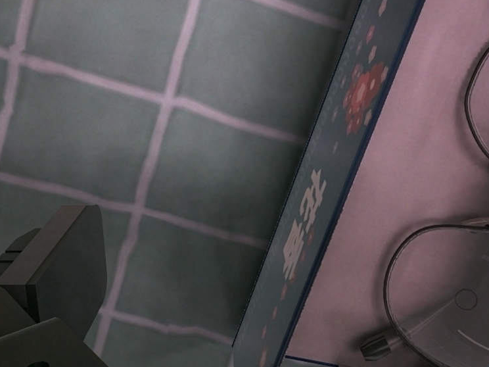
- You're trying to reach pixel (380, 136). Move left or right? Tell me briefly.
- Right, no doubt.
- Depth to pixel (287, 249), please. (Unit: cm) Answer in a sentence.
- The camera is 20 centimetres from pixel (287, 249).
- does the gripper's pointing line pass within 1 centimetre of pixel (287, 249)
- No
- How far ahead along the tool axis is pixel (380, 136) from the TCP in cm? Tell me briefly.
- 7 centimetres forward.
